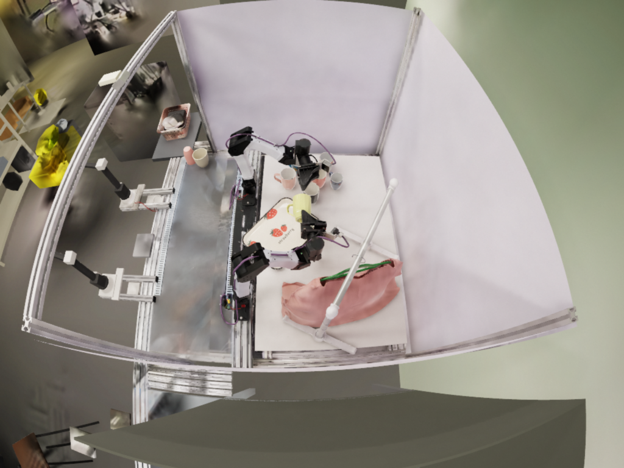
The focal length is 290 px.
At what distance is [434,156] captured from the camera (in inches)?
40.66

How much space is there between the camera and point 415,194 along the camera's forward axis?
4.107ft

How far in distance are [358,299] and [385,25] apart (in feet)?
3.792

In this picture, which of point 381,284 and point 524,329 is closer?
point 524,329

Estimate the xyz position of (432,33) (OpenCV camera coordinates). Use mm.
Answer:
(469, -782, 878)

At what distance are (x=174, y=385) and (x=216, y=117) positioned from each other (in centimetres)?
139.3

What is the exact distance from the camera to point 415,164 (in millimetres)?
1230

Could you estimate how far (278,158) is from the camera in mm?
1309

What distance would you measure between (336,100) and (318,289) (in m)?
0.992

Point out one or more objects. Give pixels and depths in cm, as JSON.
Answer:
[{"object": "light pink mug", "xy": [288, 174], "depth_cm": 156.5}, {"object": "yellow green mug", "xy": [297, 200], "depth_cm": 126.2}, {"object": "salmon basket", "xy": [173, 138], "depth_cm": 173.3}]

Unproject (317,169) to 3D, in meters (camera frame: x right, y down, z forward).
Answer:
(0.023, -0.290, 1.278)

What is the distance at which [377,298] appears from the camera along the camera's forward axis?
1192 mm

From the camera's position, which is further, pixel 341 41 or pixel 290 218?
pixel 290 218

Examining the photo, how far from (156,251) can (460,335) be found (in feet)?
4.779

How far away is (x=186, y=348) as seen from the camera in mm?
1194

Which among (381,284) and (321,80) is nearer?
(381,284)

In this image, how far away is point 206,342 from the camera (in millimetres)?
1215

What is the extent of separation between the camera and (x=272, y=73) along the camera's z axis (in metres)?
1.238
